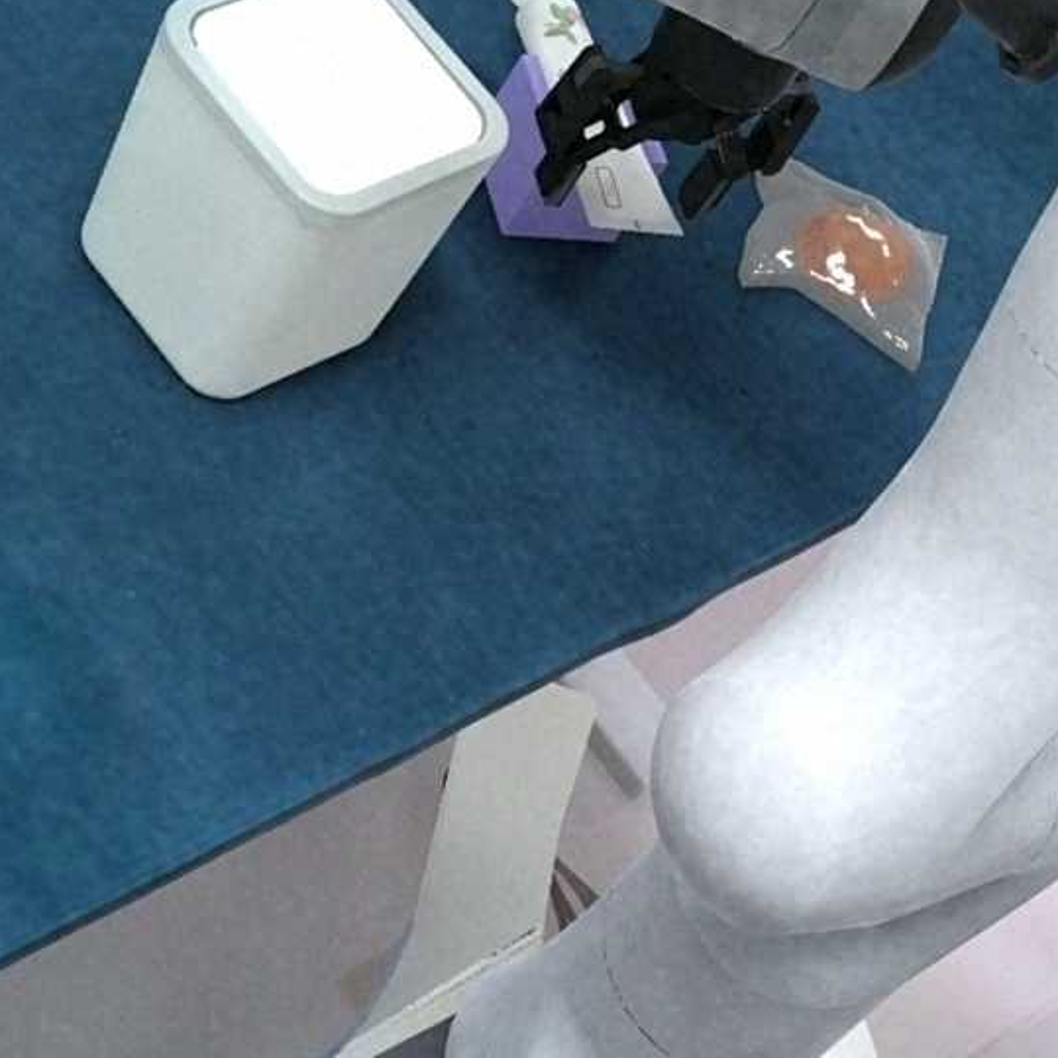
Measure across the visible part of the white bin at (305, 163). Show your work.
True size ≈ 17.5 cm
Edge pixels: (142, 74), (415, 271)
Size in the image = √((415 - 142)² + (271 - 74)²) = 337 px
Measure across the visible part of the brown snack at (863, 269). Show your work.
True size ≈ 11.4 cm
Edge pixels: (757, 216), (931, 304)
Size in the image = √((931 - 757)² + (304 - 216)²) = 195 px
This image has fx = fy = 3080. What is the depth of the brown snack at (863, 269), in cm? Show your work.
Distance from the camera = focal length · true size / size in the image = 3080 · 11.4 / 195 = 180.1 cm
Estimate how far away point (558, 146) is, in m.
1.579
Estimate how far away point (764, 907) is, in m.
1.070
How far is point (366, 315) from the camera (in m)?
1.573
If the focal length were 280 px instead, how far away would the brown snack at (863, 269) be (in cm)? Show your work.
Distance from the camera = focal length · true size / size in the image = 280 · 11.4 / 195 = 16.4 cm
